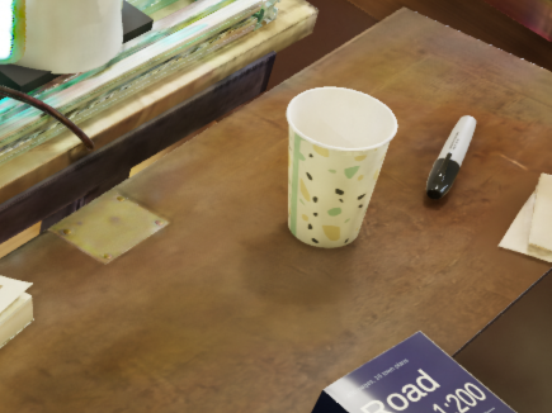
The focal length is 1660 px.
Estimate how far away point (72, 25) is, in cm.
145.3
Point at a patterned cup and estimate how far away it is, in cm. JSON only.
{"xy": [321, 172], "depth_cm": 131.7}
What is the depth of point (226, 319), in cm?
129.6
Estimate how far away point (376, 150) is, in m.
1.305
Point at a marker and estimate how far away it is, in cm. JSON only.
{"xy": [467, 123], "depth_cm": 150.8}
